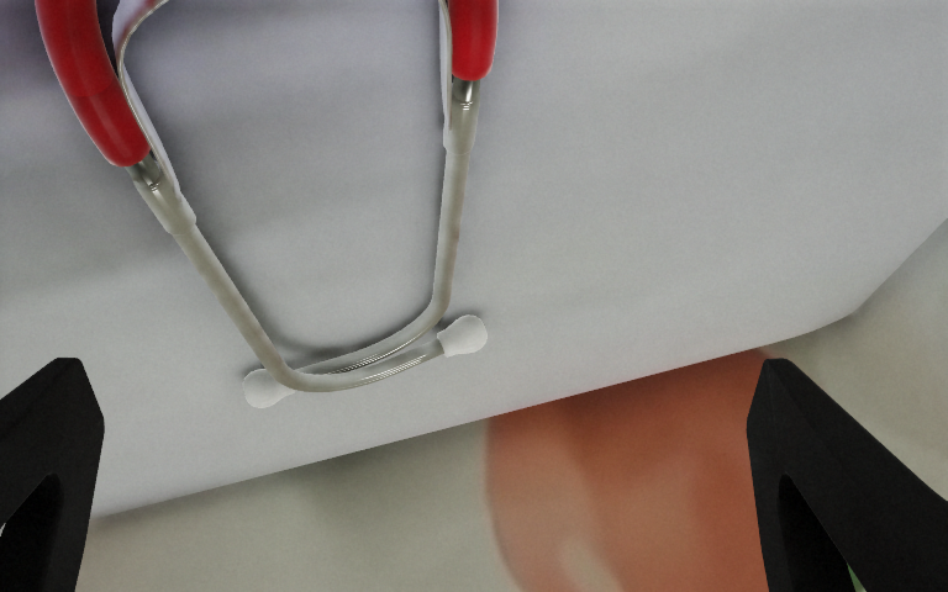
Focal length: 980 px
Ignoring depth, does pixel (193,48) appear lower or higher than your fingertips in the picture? Pixel (193,48) is higher in the picture.
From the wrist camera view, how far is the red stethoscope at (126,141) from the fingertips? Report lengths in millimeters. Distance is 70 millimeters.
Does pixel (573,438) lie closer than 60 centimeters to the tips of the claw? Yes
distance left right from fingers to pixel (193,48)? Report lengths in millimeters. Best guess: 39 millimeters to the left.
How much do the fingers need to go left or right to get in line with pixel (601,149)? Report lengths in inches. Roughly 1.4 inches to the right for pixel (601,149).
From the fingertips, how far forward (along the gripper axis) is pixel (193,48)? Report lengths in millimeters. Around 56 millimeters to go.
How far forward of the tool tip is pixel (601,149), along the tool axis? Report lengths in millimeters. I'd say 101 millimeters.
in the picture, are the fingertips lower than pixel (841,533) No.
